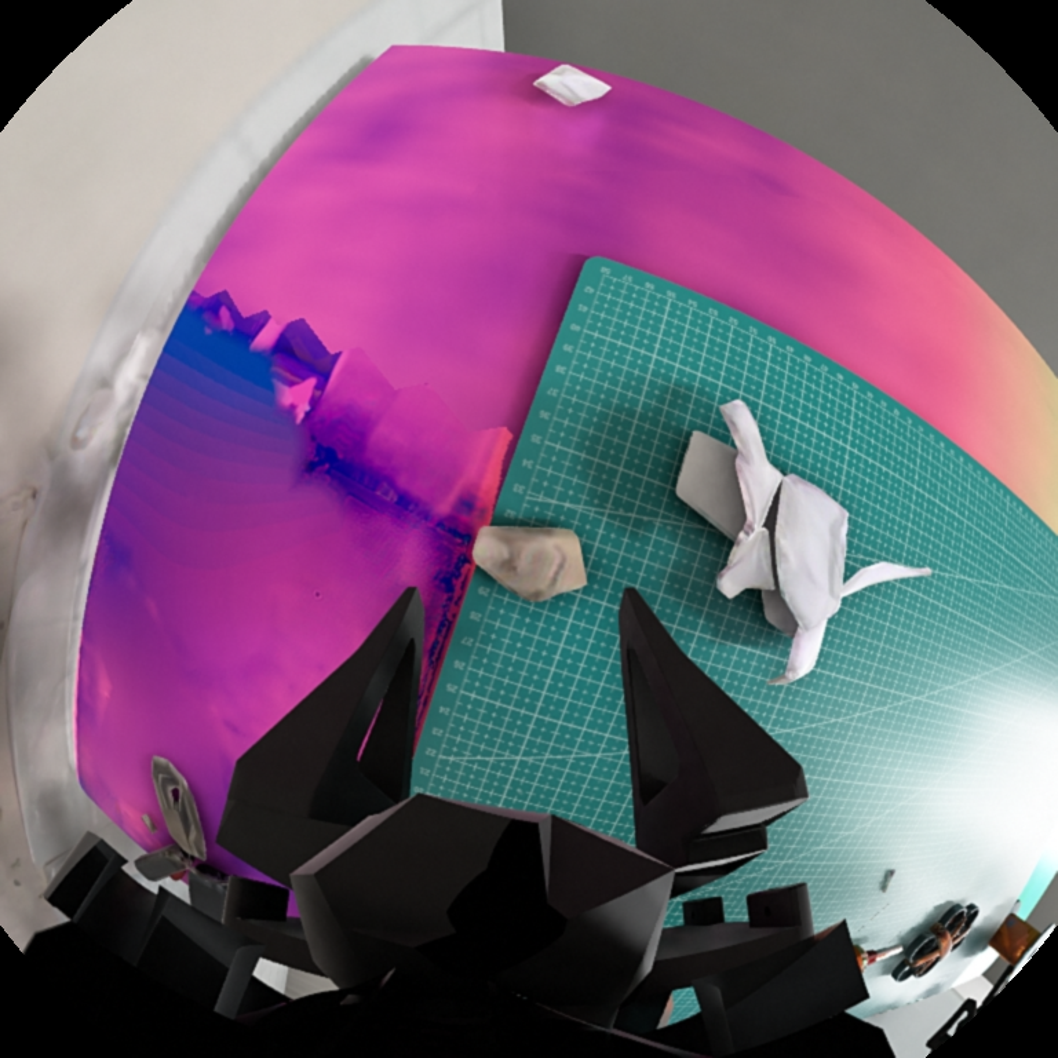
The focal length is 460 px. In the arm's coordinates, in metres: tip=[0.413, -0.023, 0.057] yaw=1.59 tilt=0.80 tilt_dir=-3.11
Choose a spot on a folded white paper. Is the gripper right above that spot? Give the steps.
Folded white paper: at (571, 88)
Going straight down, the gripper lands at: (522, 593)
Gap right in the image ≈ 0.024 m
Gap up in the image ≈ 0.264 m
Image right, in the arm's axes = (cos(yaw), sin(yaw)) = (cos(1.59), sin(1.59)) = (-0.019, 1.000)
Image up, in the arm's axes = (-sin(yaw), cos(yaw)) = (-1.000, -0.019)
Move = gap right × image right + gap up × image up = 0.024 × (-0.019, 1.000) + 0.264 × (-1.000, -0.019) = (-0.264, 0.019) m
New position = tip + move = (0.413, -0.023) + (-0.264, 0.019) = (0.149, -0.004) m
Distance to move = √((-0.264)² + 0.019²) = 0.265 m
Lined up (within 0.02 m)? 0.265 ≥ 0.02, so no
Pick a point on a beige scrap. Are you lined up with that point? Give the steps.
Beige scrap: at (525, 551)
Going straight down, the gripper lands at: (522, 593)
Gap right in the image ≈ 0.000 m
Gap up in the image ≈ 0.015 m
Image right, in the arm's axes = (cos(yaw), sin(yaw)) = (cos(1.59), sin(1.59)) = (-0.019, 1.000)
Image up, in the arm's axes = (-sin(yaw), cos(yaw)) = (-1.000, -0.019)
Move = gap right × image right + gap up × image up = 0.000 × (-0.019, 1.000) + 0.015 × (-1.000, -0.019) = (-0.015, 0.000) m
New position = tip + move = (0.413, -0.023) + (-0.015, 0.000) = (0.398, -0.023) m
Distance to move = √((-0.015)² + 0.000²) = 0.015 m
Lined up (within 0.02 m)? 0.015 < 0.02, so yes
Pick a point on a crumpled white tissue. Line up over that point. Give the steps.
Crumpled white tissue: at (752, 499)
Going straight down, the gripper lands at: (522, 593)
Gap right in the image ≈ 0.074 m
Gap up in the image ≈ 0.032 m
Image right, in the arm's axes = (cos(yaw), sin(yaw)) = (cos(1.59), sin(1.59)) = (-0.019, 1.000)
Image up, in the arm's axes = (-sin(yaw), cos(yaw)) = (-1.000, -0.019)
Move = gap right × image right + gap up × image up = 0.074 × (-0.019, 1.000) + 0.032 × (-1.000, -0.019) = (-0.033, 0.073) m
New position = tip + move = (0.413, -0.023) + (-0.033, 0.073) = (0.380, 0.050) m
Distance to move = √((-0.033)² + 0.073²) = 0.080 m
Lined up before moving (within 0.02 m)? 0.080 ≥ 0.02, so no
